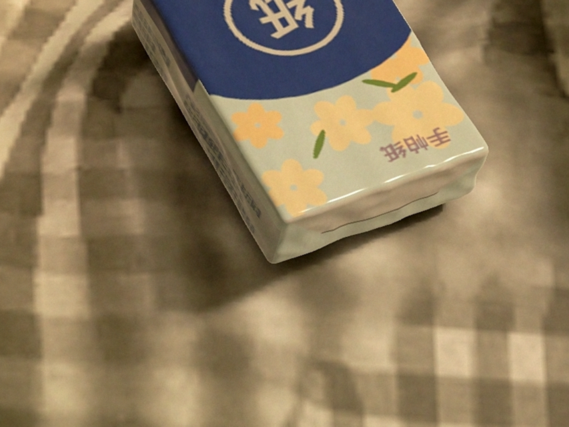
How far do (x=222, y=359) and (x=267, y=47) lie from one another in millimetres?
70

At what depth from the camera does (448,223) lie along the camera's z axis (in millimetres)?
412

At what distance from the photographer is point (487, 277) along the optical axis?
415 mm

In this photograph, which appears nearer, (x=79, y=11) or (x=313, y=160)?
(x=313, y=160)

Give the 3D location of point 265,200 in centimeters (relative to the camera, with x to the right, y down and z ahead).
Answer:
(-0.4, -0.3, 38.0)

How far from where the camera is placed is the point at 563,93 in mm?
427

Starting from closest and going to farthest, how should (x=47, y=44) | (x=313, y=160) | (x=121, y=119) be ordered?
1. (x=313, y=160)
2. (x=121, y=119)
3. (x=47, y=44)

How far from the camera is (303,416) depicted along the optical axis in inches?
15.95

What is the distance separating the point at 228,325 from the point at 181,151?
40 millimetres

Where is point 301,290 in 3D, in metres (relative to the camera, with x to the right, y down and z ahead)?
(0.004, 0.017, 0.405)

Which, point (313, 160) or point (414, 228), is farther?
point (414, 228)

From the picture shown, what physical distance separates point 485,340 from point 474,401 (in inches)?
0.55

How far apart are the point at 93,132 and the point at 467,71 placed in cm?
8.8

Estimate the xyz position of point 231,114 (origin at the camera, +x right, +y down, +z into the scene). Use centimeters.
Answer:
(-1.1, -2.1, 38.7)

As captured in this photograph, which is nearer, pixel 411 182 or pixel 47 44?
pixel 411 182

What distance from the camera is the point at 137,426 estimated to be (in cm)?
40.2

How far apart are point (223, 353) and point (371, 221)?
1.76 inches

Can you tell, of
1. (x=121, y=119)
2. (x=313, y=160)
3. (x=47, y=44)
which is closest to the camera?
(x=313, y=160)

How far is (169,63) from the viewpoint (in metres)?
0.403

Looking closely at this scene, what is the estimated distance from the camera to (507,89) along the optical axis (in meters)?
0.423

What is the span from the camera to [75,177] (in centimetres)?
41.0

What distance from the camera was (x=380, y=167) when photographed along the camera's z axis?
1.264 ft

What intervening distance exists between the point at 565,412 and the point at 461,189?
0.059 m
